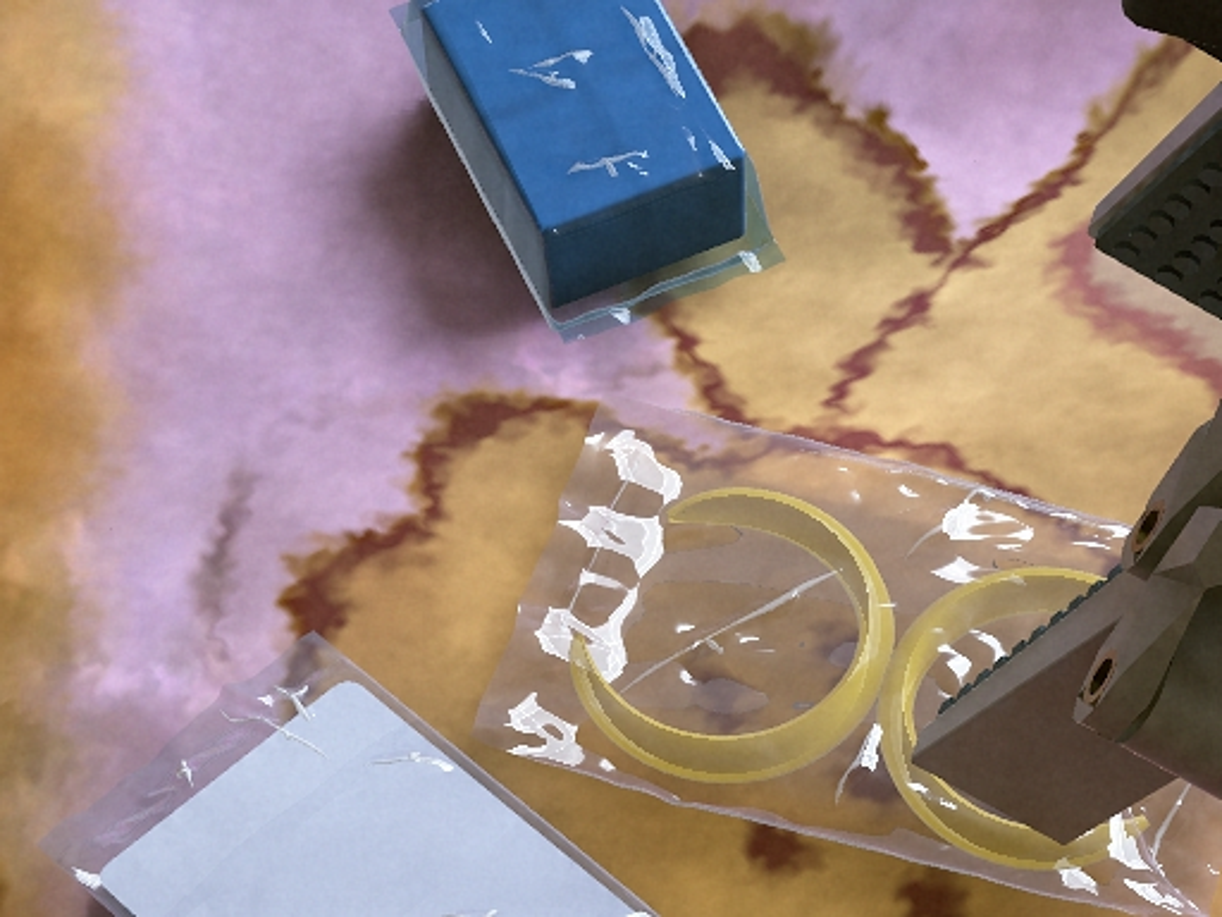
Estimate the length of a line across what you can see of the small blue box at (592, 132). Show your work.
Actual size: about 3.3 cm
Edges: (477, 193), (701, 75)
Size in the image = sqrt((701 - 477)^2 + (193 - 75)^2) = 253 px
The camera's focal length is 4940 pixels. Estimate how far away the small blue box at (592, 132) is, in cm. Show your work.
Depth = focal length * actual size / size in the image = 4940 * 3.3 / 253 = 64.4 cm
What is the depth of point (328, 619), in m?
0.616
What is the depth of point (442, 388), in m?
0.634
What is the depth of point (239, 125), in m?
0.658
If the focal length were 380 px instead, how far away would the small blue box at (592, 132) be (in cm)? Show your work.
Depth = focal length * actual size / size in the image = 380 * 3.3 / 253 = 5.0 cm
